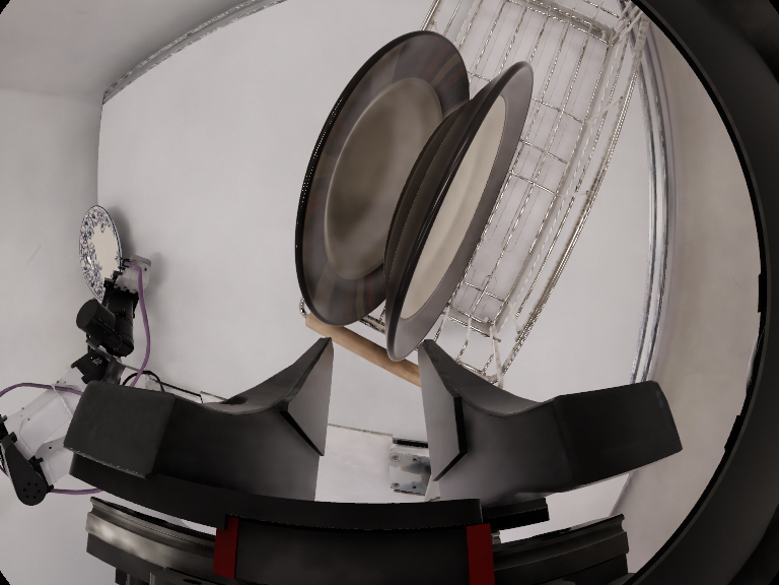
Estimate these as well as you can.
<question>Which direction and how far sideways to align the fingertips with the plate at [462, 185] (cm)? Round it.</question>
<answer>Something like 7 cm right.</answer>
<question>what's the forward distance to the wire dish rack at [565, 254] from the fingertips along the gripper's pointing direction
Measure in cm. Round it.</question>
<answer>Around 8 cm forward.</answer>
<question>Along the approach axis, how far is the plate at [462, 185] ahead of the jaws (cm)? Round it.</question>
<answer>It's 15 cm.</answer>
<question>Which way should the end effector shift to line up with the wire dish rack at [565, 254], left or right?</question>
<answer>Right, judging by the image.</answer>
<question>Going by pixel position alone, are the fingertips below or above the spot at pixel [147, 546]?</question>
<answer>In the image, the fingertips are above the spot at pixel [147, 546].</answer>
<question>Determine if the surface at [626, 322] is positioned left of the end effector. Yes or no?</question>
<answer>no</answer>
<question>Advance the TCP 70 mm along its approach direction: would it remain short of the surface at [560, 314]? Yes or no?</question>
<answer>yes</answer>
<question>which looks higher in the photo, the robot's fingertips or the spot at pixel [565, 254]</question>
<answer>In the photo, the spot at pixel [565, 254] appears higher than the robot's fingertips.</answer>
